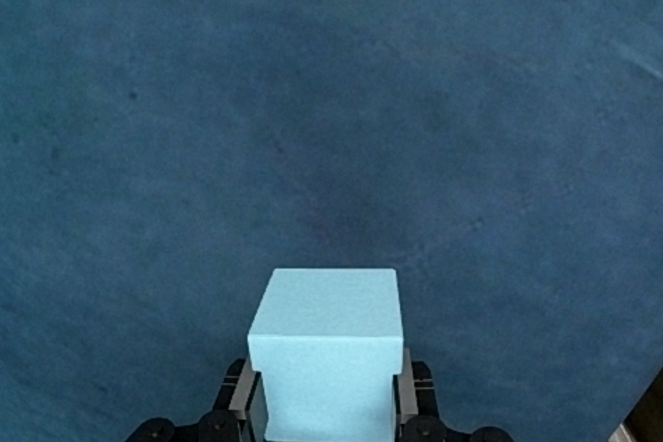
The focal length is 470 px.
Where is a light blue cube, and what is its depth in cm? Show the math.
Pixel: (319, 350)
Endpoints: (250, 356), (402, 356)
Span in the image = 402 - 250 = 152 px
True span ≈ 4.9 cm
Distance from the camera = focal length * true span / span in the image = 470 * 4.9 / 152 = 15.2 cm
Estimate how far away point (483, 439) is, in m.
0.12
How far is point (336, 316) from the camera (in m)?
0.15
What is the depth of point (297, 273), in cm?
18.4
